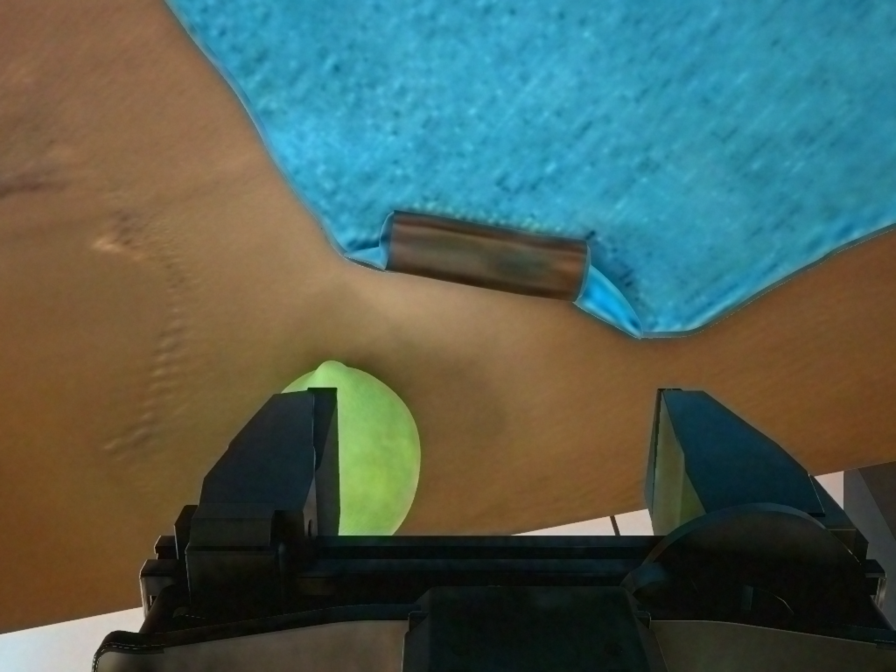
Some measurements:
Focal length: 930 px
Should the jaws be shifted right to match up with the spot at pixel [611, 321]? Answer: yes
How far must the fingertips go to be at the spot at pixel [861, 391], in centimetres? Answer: 15.0
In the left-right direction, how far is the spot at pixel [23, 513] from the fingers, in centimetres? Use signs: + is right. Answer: -14.2
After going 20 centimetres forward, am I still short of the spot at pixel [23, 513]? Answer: no
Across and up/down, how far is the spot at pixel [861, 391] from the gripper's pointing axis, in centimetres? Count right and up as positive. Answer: [11.1, -2.8]
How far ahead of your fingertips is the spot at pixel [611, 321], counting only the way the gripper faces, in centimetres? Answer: 7.6
